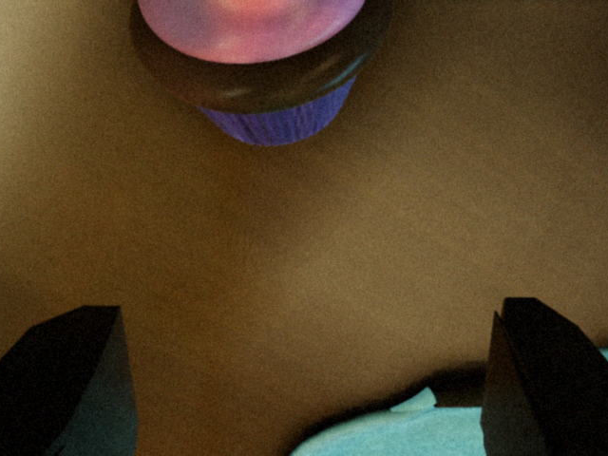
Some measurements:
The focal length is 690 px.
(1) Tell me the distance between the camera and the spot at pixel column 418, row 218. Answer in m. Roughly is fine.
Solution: It's about 0.19 m away.
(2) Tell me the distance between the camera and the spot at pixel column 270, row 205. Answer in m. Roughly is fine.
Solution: It's about 0.18 m away.
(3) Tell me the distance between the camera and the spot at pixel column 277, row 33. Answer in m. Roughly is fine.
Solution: It's about 0.11 m away.
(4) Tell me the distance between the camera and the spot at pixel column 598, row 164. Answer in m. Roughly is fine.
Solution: It's about 0.18 m away.
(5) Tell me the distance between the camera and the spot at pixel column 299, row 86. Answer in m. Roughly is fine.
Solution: It's about 0.12 m away.
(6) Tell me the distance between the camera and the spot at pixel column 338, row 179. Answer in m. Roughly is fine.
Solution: It's about 0.18 m away.
